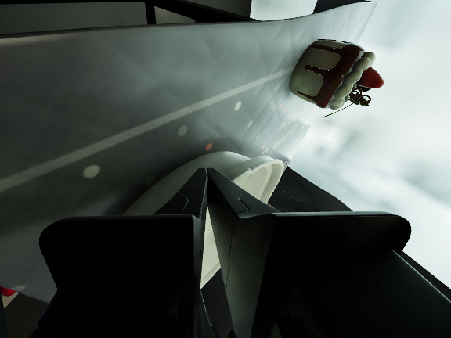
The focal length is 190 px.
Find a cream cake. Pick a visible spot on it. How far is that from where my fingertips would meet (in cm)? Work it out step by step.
Where the fingertips would meet: at (205, 176), depth ≈ 11.2 cm
Cream cake: at (313, 74), depth ≈ 19.5 cm
Ahead = object depth − fingertip depth = 19.5 − 11.2 = 8.3 cm
Right of the fingertips ≈ 11.0 cm
Down from the fingertips ≈ -9.3 cm
Straight-line distance = √(ahead² + right² + down²) = √(8.3² + 11.0² + (-9.3)²) = 16.6 cm
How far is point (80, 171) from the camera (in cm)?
10.3
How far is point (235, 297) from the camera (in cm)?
6.3
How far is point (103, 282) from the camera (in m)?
0.04
